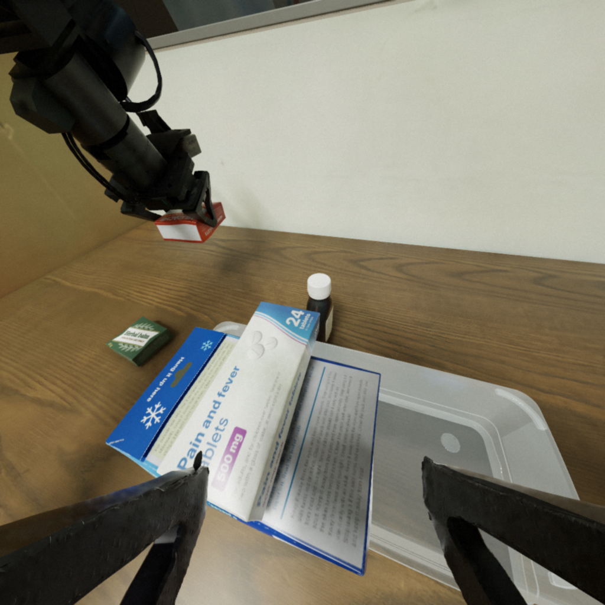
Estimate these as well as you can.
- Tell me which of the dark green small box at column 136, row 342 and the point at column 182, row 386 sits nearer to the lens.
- The point at column 182, row 386.
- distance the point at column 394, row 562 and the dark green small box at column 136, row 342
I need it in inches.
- ~15.3 inches.
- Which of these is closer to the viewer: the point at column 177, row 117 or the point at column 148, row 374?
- The point at column 148, row 374.
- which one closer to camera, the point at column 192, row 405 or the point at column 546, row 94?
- The point at column 192, row 405.
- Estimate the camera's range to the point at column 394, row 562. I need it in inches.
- ~7.0 inches.
